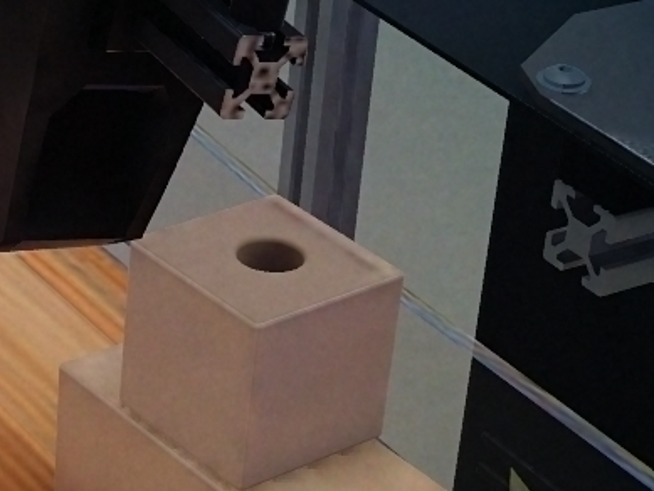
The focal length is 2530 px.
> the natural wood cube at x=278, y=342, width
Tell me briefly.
For the natural wood cube at x=278, y=342, the width is 0.041 m.
